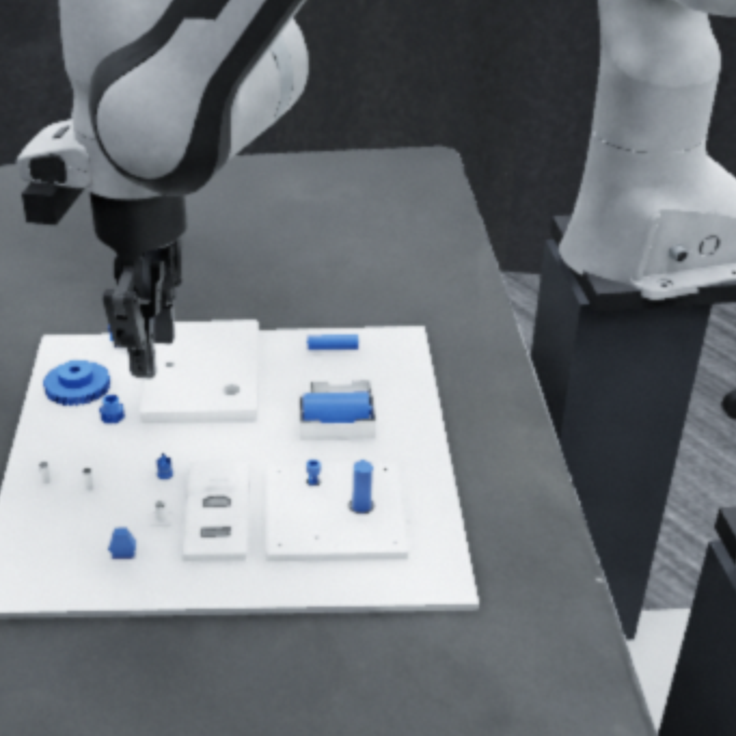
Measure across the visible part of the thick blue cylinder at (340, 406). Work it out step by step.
Physical span ≈ 6.0 cm
Edges: (302, 408), (370, 406)
Span in the image = √((370 - 302)² + (408 - 406)²) = 68 px
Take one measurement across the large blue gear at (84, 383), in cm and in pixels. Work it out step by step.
Physical span ≈ 6.2 cm
Edges: (43, 383), (109, 383)
Span in the image = 109 - 43 = 66 px
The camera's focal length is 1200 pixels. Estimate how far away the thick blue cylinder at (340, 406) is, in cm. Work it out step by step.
Distance from the camera = focal length · physical span / span in the image = 1200 · 6.0 / 68 = 105.9 cm
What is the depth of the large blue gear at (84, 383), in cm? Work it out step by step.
Distance from the camera = focal length · physical span / span in the image = 1200 · 6.2 / 66 = 112.7 cm
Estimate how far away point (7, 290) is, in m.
1.296
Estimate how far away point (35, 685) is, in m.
0.853
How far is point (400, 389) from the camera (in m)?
1.112
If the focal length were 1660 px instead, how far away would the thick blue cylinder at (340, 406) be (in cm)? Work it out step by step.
Distance from the camera = focal length · physical span / span in the image = 1660 · 6.0 / 68 = 146.5 cm
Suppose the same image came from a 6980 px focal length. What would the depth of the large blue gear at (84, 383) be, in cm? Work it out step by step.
Distance from the camera = focal length · physical span / span in the image = 6980 · 6.2 / 66 = 655.7 cm
